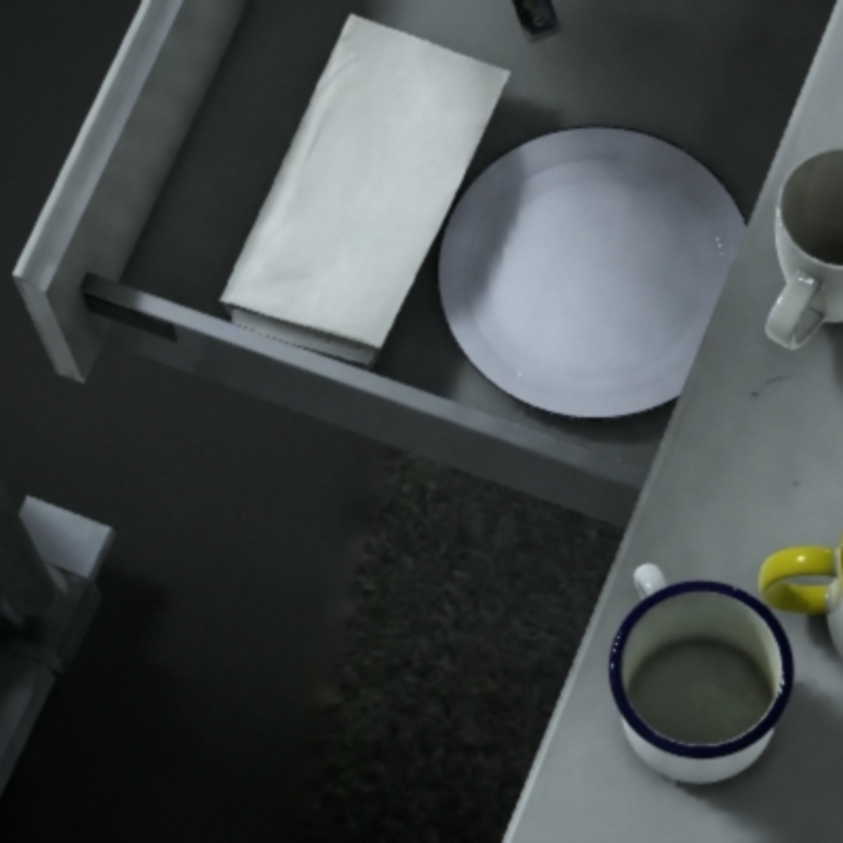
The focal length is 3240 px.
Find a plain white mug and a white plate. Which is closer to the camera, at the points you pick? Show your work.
Plain white mug: pixel (827, 258), depth ≈ 178.9 cm
White plate: pixel (580, 312), depth ≈ 199.8 cm
Comparison: 178.9 < 199.8
Answer: plain white mug
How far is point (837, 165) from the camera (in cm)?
172.2
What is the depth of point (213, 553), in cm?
269.7
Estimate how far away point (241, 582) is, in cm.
268.7
